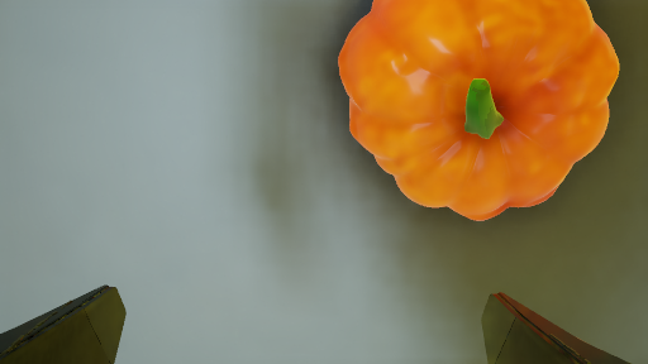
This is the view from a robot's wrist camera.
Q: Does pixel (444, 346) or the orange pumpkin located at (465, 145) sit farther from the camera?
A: pixel (444, 346)
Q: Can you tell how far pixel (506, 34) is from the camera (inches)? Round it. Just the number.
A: 6
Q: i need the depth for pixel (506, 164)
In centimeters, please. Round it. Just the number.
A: 18
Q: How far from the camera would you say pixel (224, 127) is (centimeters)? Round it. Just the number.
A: 22
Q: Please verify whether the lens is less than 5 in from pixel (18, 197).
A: no
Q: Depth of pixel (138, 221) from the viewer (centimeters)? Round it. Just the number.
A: 24
